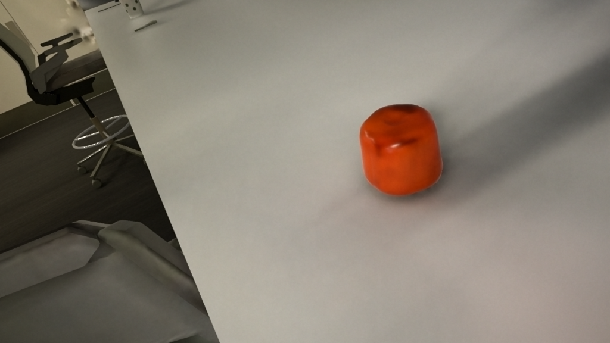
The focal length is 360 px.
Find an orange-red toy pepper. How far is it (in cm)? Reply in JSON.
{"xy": [411, 155], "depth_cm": 21.9}
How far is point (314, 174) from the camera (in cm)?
28.9
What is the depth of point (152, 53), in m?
0.820
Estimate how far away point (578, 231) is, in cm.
18.8
